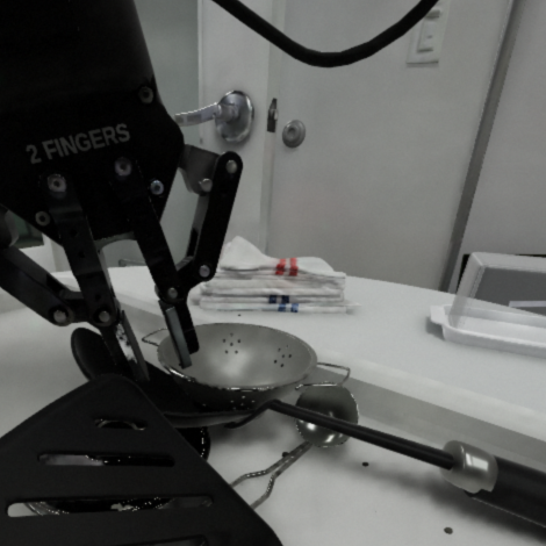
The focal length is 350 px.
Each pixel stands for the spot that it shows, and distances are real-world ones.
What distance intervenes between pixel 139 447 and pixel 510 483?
148mm

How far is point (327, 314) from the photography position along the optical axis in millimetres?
420

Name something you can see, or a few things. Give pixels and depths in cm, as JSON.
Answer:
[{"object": "steel colander", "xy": [258, 351], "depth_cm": 24.7}, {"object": "folded towel", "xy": [250, 267], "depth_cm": 39.9}, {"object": "black serving spoon", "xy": [530, 494], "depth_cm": 13.3}, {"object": "plastic butter dish", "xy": [501, 345], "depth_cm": 34.7}, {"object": "steel wire-handled spoon", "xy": [304, 428], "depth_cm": 18.8}, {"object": "folded white towels", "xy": [300, 307], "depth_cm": 41.2}]

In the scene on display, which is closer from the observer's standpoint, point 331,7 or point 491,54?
point 491,54

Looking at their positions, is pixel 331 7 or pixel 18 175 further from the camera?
pixel 331 7

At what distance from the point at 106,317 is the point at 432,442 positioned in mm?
190

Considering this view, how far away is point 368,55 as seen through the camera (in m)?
0.181

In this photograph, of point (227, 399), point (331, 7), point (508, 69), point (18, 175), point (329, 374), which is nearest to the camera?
point (18, 175)

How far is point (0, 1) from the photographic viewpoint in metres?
0.109

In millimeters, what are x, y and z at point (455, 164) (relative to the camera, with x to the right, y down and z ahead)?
(392, -196, 953)

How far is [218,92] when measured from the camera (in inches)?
32.20

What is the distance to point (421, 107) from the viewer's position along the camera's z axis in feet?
3.174

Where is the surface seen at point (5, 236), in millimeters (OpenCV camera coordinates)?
(-116, -10, 140)

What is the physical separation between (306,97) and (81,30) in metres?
0.997

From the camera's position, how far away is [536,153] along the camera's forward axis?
2.920 ft

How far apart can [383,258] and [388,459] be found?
2.901 feet

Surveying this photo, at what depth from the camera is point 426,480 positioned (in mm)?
164

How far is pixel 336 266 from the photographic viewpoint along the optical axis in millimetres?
1077
